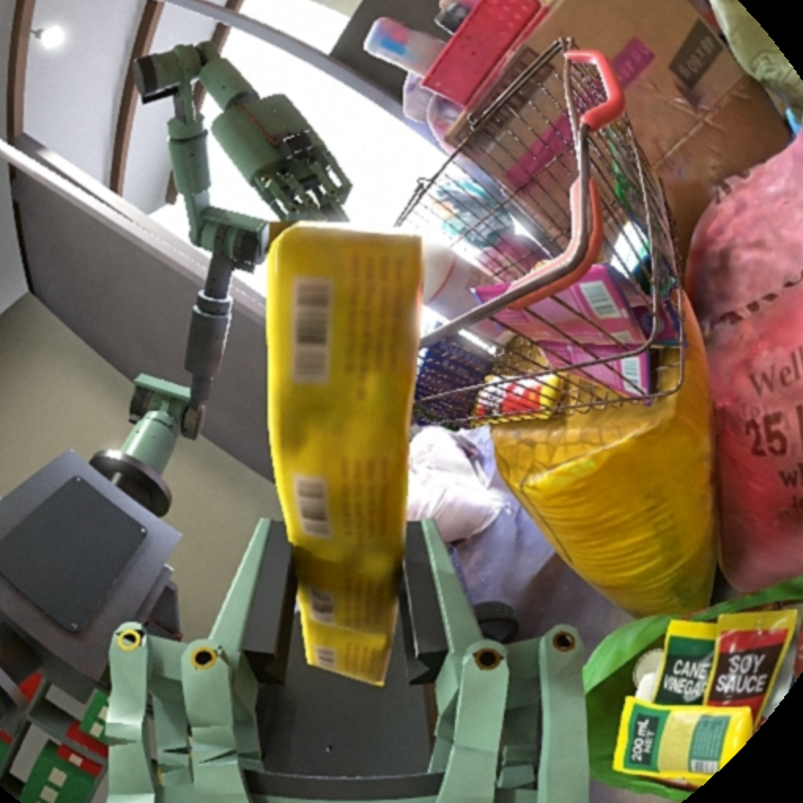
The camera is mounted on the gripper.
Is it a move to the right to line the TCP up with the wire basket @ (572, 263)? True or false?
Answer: True.
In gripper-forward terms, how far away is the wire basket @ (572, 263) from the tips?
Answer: About 2.8 centimeters.
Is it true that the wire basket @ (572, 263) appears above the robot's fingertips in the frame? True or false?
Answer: True.
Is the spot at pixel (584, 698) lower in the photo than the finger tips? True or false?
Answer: True.
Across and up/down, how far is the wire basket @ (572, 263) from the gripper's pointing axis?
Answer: 8.1 centimeters right, 9.4 centimeters up.
